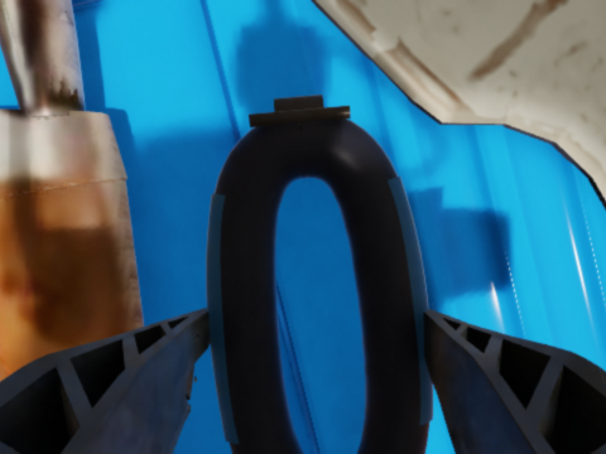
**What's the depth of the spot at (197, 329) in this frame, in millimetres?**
From the viewpoint of this photo, the spot at (197, 329) is 105mm away.

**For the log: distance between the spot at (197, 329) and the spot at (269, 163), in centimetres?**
The 3D distance between the spot at (197, 329) and the spot at (269, 163) comes to 4cm.

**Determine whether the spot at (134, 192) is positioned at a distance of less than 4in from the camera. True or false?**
False.

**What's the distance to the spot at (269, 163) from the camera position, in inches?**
The distance from the camera to the spot at (269, 163) is 4in.

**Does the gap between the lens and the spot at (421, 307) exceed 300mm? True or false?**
False.

